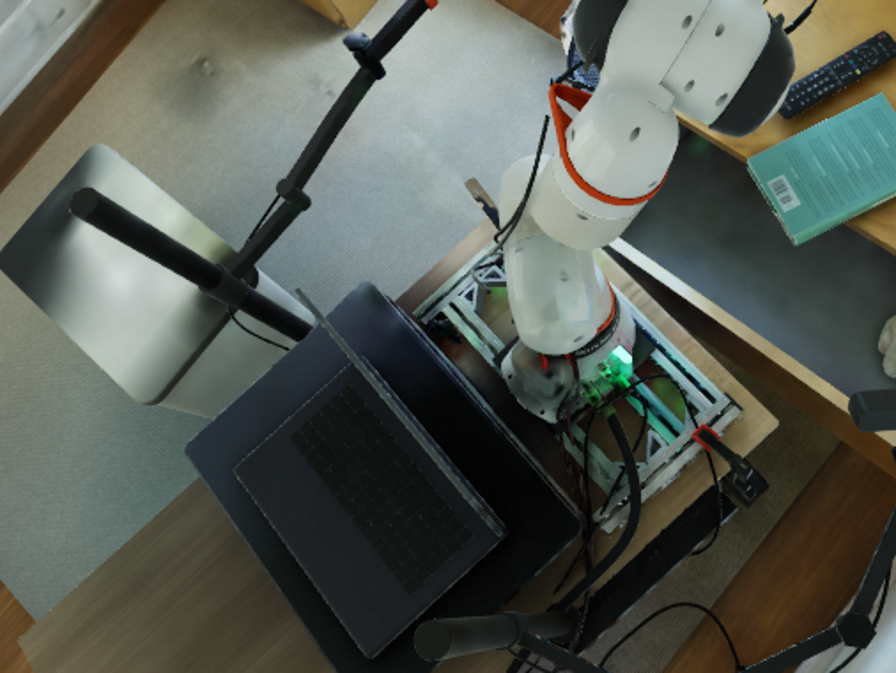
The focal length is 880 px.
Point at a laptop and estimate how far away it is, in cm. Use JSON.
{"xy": [374, 473], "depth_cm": 124.2}
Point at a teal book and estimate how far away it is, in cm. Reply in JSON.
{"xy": [813, 177], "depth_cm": 137.9}
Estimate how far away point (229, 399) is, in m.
2.280
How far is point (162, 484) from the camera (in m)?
2.371
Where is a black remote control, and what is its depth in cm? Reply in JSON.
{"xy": [808, 87], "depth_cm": 141.8}
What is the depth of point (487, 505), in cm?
120.9
